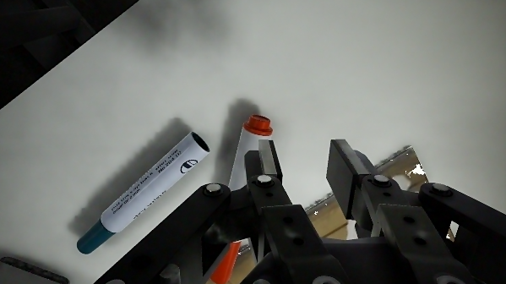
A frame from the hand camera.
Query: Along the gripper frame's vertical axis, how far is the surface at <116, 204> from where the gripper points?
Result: Down by 0.06 metres.
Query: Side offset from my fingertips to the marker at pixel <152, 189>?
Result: Left by 0.09 metres.
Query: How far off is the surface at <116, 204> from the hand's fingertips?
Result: 0.14 metres.
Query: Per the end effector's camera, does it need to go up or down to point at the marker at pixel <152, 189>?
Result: Down.
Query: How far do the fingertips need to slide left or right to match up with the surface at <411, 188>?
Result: Right by 0.11 metres.
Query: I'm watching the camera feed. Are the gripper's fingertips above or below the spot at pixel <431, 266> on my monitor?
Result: Above.
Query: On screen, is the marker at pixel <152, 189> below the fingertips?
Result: Yes.
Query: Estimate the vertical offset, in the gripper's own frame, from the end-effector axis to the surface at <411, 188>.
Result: Down by 0.07 metres.
